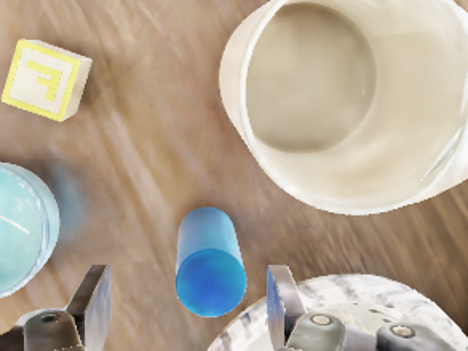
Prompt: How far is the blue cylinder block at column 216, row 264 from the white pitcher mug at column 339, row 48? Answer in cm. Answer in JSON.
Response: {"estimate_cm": 12}

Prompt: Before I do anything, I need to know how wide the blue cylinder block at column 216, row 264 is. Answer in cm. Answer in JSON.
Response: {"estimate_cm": 3}

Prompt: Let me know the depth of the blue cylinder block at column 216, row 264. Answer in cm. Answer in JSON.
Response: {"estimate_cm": 21}

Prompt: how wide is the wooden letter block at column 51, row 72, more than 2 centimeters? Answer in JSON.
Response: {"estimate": true}

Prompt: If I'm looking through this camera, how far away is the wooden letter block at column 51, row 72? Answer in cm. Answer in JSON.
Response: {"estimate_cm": 23}

